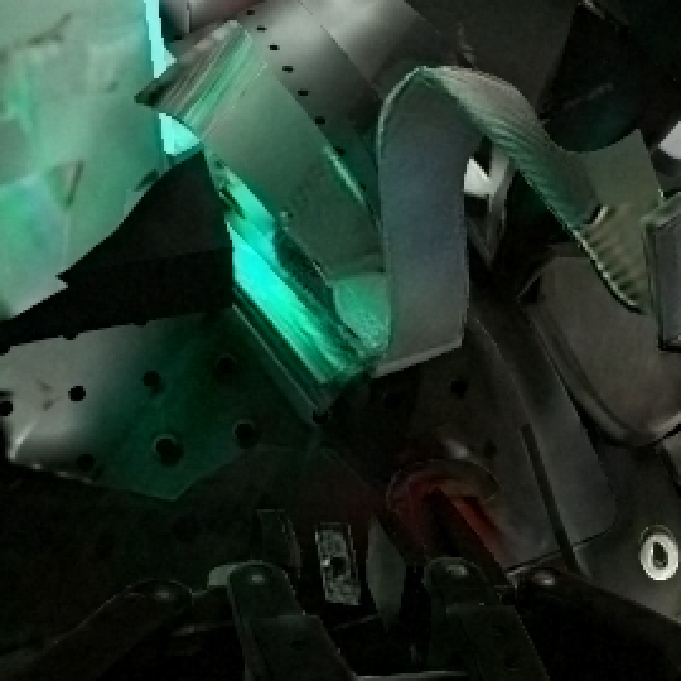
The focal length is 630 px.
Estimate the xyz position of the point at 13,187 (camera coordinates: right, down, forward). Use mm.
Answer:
(-77, -40, 135)

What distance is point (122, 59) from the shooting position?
0.15 meters

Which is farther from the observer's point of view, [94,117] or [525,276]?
[525,276]

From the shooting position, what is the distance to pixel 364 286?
0.20 m

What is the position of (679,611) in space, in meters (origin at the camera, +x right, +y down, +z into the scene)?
(0.131, 0.092, 0.196)

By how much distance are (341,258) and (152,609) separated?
125 mm

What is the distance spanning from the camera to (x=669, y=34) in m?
0.15

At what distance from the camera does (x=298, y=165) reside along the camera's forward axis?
0.577 ft

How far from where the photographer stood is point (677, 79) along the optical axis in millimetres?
167

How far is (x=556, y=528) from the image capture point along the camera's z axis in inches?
7.28

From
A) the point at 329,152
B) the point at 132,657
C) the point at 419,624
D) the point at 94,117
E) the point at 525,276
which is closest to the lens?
the point at 132,657

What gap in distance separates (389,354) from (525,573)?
0.08m

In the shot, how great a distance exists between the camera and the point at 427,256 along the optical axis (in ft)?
0.57

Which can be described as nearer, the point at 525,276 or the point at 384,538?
the point at 384,538

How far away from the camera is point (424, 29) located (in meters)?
0.41

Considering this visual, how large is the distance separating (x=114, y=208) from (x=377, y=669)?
0.511 ft
